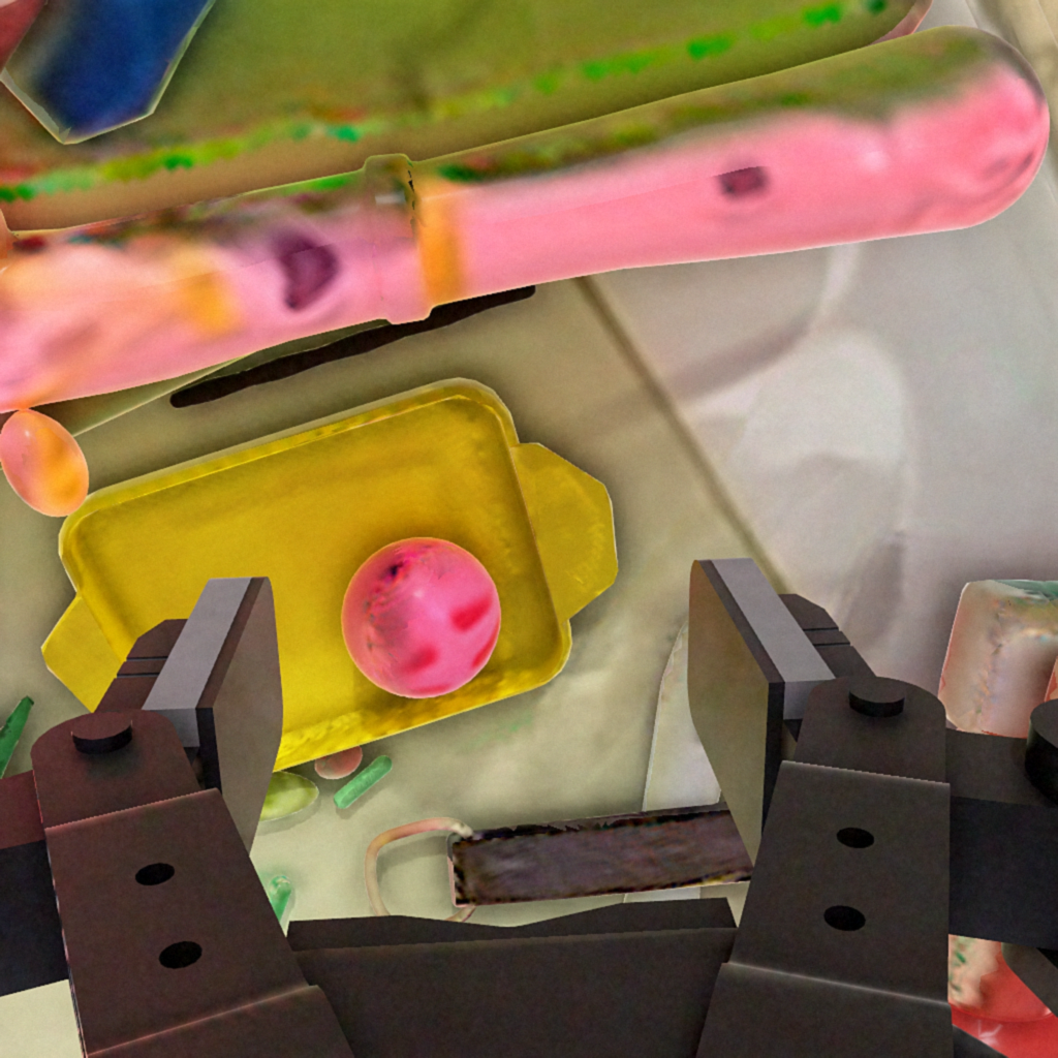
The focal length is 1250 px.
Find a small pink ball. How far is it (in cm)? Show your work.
Pixel: (394, 626)
Opposite edges: (340, 617), (501, 617)
Span in the image = 501 - 340 = 161 px
Actual span ~ 3.3 cm
Distance = focal length * actual span / span in the image = 1250 * 3.3 / 161 = 25.6 cm
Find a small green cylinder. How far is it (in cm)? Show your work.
Pixel: (340, 798)
Opposite edges: (335, 805), (390, 758)
Span in the image = sqrt((390 - 335)**2 + (805 - 758)**2) = 72 px
Actual span ~ 1.8 cm
Distance = focal length * actual span / span in the image = 1250 * 1.8 / 72 = 31.2 cm
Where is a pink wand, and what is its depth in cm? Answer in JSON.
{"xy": [781, 158], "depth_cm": 19.8}
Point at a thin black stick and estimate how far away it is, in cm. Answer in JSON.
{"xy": [436, 319], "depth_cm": 26.2}
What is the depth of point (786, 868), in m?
0.081
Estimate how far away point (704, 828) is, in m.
0.307
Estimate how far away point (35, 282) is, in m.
0.194
